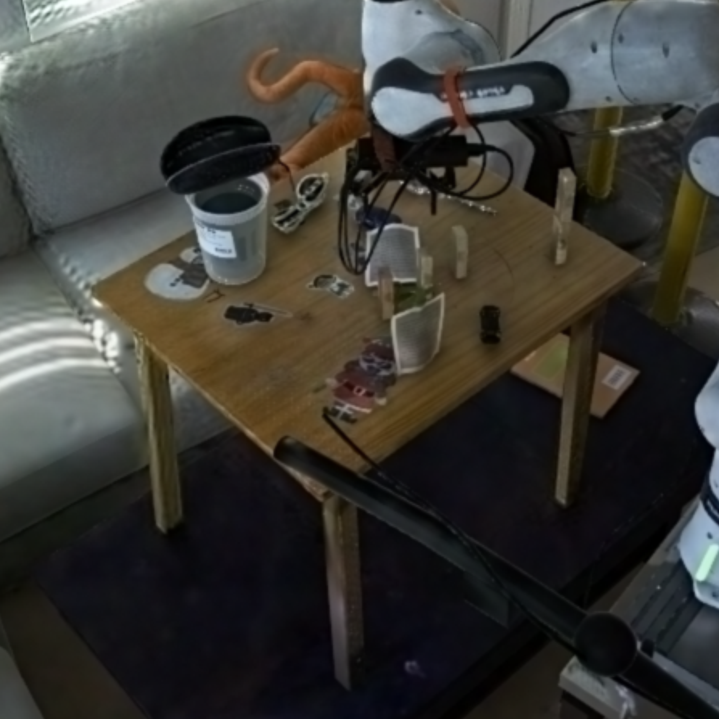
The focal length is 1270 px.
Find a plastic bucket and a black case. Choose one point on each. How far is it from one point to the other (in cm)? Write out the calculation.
Plastic bucket: pixel (238, 232), depth ≈ 172.4 cm
Black case: pixel (206, 148), depth ≈ 176.9 cm
Gap across the image ≈ 12.7 cm
Depth gap = 176.9 − 172.4 = 4.5 cm
Straight-line distance = √(gap across the image² + depth gap²) = √(12.7² + 4.5²) = 13.5 cm
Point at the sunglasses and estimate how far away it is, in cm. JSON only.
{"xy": [288, 219], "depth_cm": 187.9}
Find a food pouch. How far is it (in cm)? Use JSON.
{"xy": [414, 335], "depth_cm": 161.8}
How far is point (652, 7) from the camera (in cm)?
129.4
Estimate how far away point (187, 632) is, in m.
1.997
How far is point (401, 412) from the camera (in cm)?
160.6
